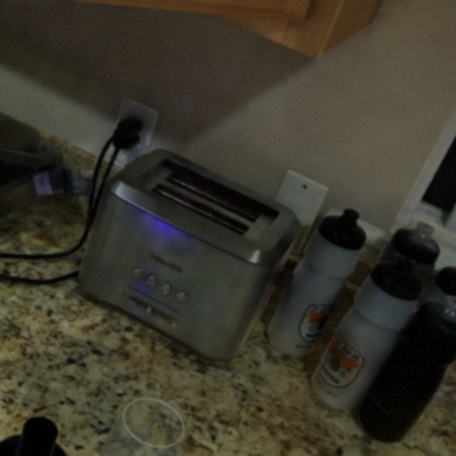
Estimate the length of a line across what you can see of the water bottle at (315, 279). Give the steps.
True size ≈ 7.4 cm
Endpoints: (294, 269), (341, 292)
Size in the image = sqrt((341 - 294)^2 + (292 - 269)^2) = 52 px
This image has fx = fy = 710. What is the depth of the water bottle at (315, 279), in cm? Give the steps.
Distance from the camera = focal length * true size / size in the image = 710 * 7.4 / 52 = 101.0 cm
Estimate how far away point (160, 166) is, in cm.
106.7
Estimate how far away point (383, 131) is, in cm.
100.9
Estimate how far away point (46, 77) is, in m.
1.23
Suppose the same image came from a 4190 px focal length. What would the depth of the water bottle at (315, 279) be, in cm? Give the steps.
Distance from the camera = focal length * true size / size in the image = 4190 * 7.4 / 52 = 596.3 cm
